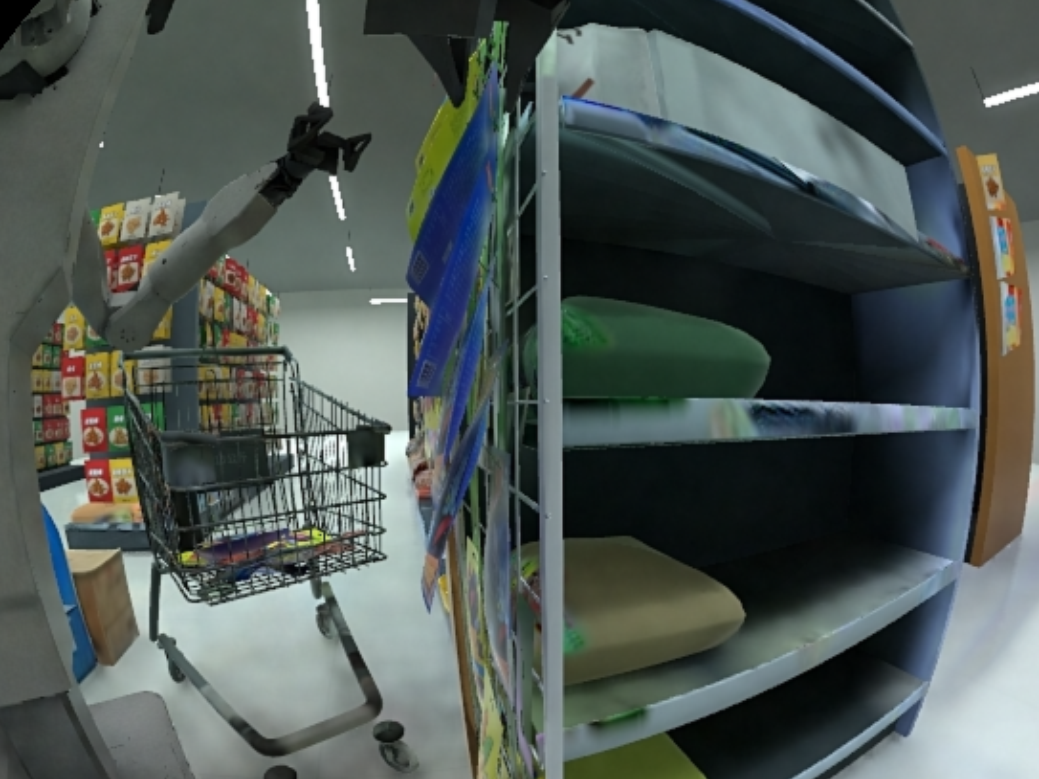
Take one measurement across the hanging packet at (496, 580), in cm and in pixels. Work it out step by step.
Physical size ≈ 16.9 cm
Edge pixels: (495, 446), (498, 675)
Apparent size = √((498 − 495)² + (675 − 446)²) = 229 px
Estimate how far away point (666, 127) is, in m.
0.34
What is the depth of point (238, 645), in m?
1.16
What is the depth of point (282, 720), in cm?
86.5
